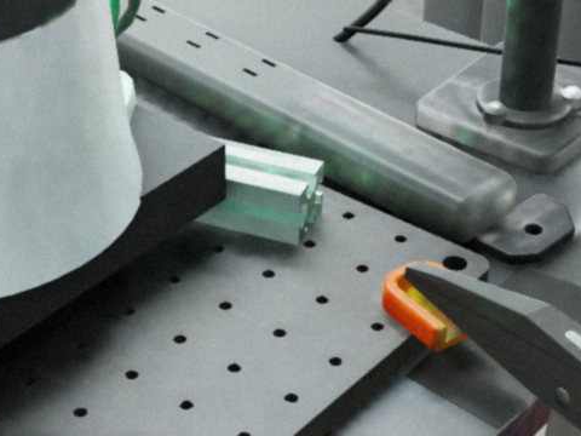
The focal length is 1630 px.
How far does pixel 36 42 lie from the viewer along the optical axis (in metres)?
0.52

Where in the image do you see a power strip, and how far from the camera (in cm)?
(323, 114), 69.9 cm

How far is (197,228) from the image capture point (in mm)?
643

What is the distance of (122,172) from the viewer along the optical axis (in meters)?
0.57

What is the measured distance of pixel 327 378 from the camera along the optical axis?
569 millimetres

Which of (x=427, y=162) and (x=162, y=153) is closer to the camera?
(x=162, y=153)

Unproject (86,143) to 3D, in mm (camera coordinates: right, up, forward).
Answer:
(-68, 25, 547)

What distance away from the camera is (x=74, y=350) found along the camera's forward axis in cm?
57.9

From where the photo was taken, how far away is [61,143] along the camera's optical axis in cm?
53.6

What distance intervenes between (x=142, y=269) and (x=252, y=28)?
22.2 centimetres

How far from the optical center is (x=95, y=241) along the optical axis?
1.824 feet

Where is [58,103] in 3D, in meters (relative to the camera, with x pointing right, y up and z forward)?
(-0.075, 0.037, 0.530)

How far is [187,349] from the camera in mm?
581

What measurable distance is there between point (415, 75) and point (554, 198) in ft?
0.38

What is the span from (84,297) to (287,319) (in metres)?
0.08

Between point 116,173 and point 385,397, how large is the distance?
124 mm

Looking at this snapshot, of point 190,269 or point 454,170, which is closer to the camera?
point 190,269

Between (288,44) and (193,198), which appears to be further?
(288,44)
